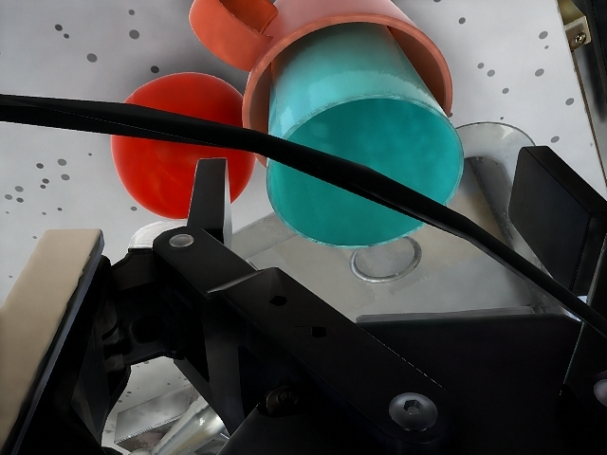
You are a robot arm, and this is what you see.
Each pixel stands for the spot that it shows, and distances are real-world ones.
how far is it the point at 132,277 to the point at 381,181
6.6 centimeters
how far is it the point at 539,363 to the point at 114,364
7.3 centimeters
how far is it the point at 518,243 to the point at 271,14
21.6 centimeters
Is the point at 419,158 more in the foreground than the point at 381,181? Write 1 for yes and 0 for no.
0
Which of the two, the point at 132,277 or the point at 271,14, is further from the camera?
the point at 271,14
Is the point at 114,364 farther from the camera than the point at 518,243? Write 1 for yes and 0 for no.
0
Depth to the point at 539,363, please.
8.7 centimeters
